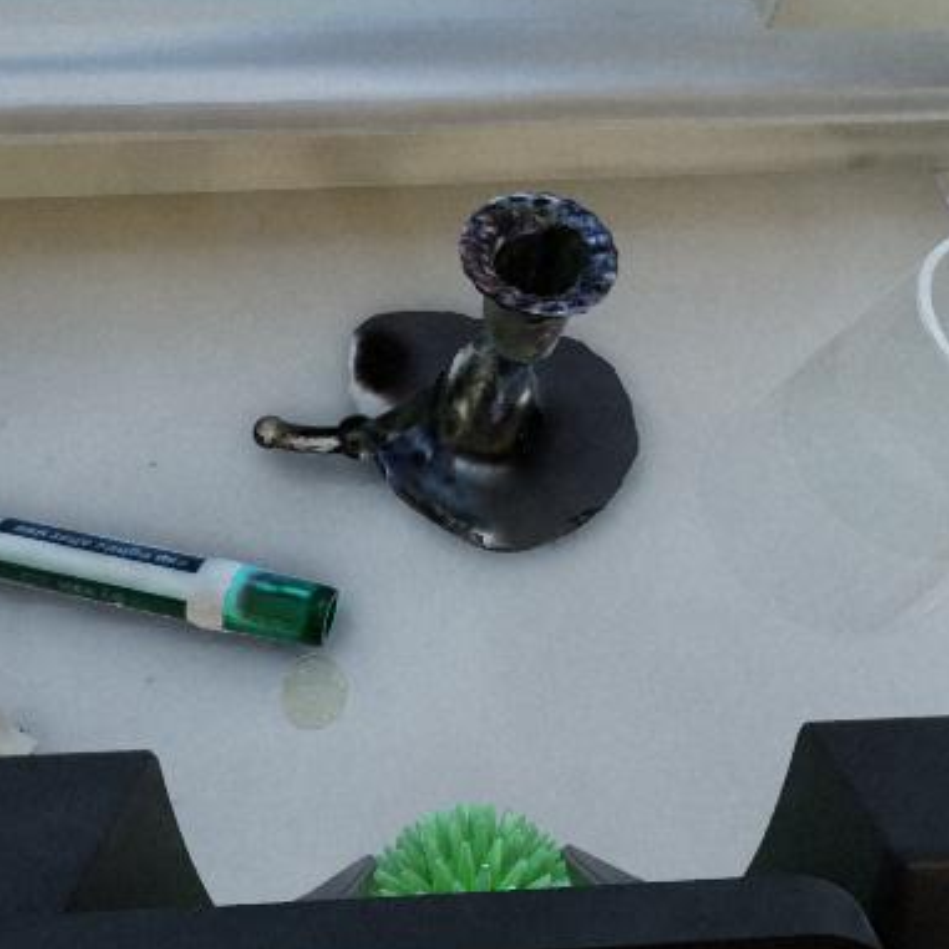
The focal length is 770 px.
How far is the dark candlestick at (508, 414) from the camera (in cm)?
27.5
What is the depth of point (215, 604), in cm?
21.1
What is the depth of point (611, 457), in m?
0.257
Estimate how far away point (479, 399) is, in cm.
23.4
